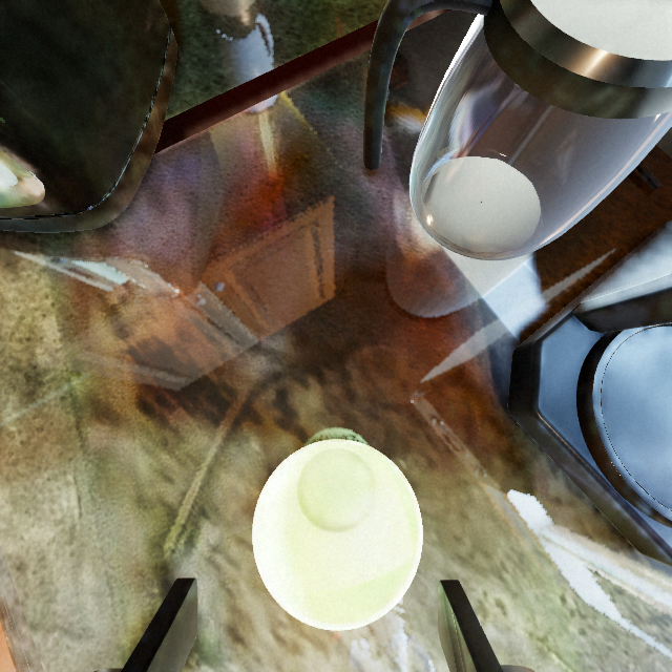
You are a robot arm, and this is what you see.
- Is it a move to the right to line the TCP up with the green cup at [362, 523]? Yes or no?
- yes
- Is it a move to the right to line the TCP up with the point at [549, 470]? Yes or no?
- yes
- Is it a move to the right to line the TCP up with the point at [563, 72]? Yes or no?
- yes
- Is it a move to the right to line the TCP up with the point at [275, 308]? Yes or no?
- no
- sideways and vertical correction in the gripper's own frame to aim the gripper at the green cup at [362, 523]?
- 0.9 inches right and 1.4 inches down
